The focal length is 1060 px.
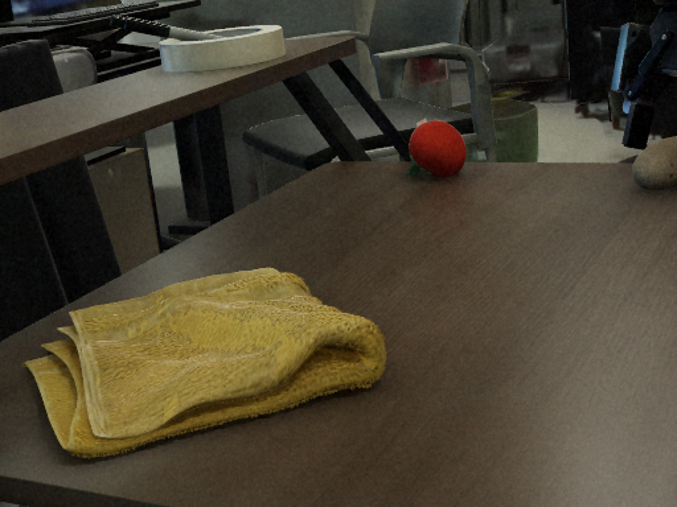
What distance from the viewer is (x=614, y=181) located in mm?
919

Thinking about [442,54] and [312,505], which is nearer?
[312,505]

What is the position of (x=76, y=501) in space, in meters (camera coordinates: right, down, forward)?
(-0.125, 0.118, 0.504)

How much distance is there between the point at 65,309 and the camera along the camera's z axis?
0.750m

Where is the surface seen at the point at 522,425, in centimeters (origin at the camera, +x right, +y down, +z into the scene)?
(8.9, 8.4, 51.5)

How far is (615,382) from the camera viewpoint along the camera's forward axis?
550mm

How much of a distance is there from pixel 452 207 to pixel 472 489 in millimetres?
453

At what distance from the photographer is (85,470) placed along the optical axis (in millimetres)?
519

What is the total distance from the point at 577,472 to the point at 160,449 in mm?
204

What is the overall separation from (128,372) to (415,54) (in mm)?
1818

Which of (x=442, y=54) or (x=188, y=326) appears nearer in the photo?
(x=188, y=326)

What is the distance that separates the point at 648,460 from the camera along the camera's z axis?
47.3 cm

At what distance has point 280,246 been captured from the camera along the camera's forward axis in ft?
2.759

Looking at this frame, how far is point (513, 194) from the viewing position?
913mm

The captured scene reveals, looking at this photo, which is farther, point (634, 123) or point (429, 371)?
point (634, 123)

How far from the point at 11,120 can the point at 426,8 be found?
201.4 centimetres

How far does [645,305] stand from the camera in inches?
25.36
